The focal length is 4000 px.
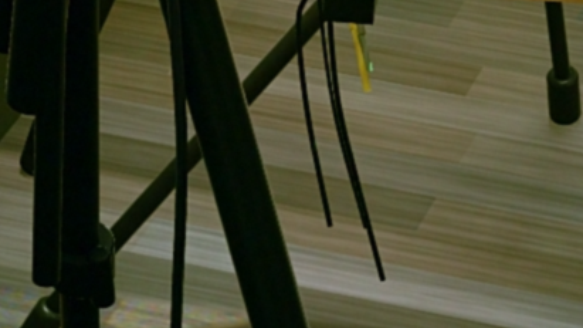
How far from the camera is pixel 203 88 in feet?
6.766

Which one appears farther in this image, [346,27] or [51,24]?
[346,27]

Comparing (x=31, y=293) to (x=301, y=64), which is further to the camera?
(x=31, y=293)

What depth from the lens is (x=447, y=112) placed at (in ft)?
12.912

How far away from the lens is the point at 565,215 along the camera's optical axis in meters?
3.771

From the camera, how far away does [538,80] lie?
13.125 ft

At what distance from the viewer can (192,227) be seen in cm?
372.6

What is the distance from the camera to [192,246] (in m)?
3.697

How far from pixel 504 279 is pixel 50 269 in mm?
1488

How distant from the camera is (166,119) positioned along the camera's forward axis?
3.903 metres

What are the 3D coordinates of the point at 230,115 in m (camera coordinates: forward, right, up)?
(2.067, -0.032, 0.025)

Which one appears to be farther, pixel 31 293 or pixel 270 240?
pixel 31 293

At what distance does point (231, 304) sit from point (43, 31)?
1487 mm

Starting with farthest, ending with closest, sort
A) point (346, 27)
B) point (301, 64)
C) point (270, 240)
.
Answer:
1. point (346, 27)
2. point (301, 64)
3. point (270, 240)

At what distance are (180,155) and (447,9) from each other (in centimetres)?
206.4

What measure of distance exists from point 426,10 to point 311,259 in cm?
51.6

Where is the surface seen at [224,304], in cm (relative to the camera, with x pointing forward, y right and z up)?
(361.1, -6.0, -12.7)

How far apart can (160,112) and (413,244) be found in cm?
33.8

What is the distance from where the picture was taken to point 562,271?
3681 millimetres

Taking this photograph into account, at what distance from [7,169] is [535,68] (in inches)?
22.31

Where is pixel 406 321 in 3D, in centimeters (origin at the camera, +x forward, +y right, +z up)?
(359.6, 10.3, -14.2)

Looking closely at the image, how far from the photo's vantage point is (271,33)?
13.344 feet

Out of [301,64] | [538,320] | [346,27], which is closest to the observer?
[301,64]
